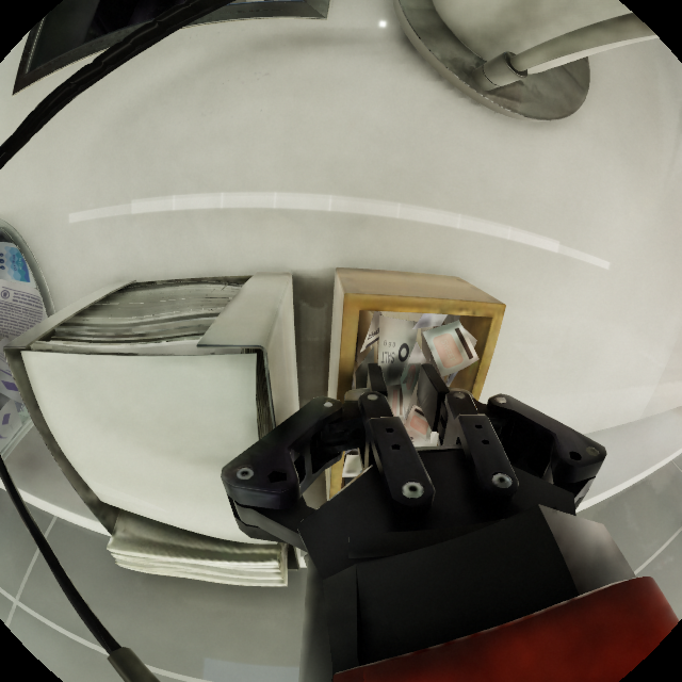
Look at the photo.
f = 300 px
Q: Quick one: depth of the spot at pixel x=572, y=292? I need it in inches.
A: 8.5
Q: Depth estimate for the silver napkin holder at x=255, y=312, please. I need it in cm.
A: 11.5
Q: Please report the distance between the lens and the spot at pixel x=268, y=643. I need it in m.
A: 0.123
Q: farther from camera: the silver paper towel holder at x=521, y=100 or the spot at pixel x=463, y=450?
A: silver paper towel holder at x=521, y=100
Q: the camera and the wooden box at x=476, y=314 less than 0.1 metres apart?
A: No.
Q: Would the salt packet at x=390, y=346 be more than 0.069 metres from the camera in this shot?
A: Yes.
